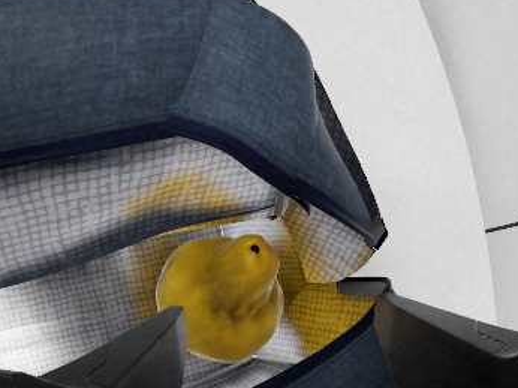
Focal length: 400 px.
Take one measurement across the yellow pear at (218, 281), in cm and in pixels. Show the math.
True size: about 6.7 cm
Edge pixels: (214, 236), (225, 362)
Size in the image = sqrt((225 - 214)^2 + (362 - 236)^2) = 126 px
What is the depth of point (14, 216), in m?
0.115
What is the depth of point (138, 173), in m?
0.132
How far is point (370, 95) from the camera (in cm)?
36.3
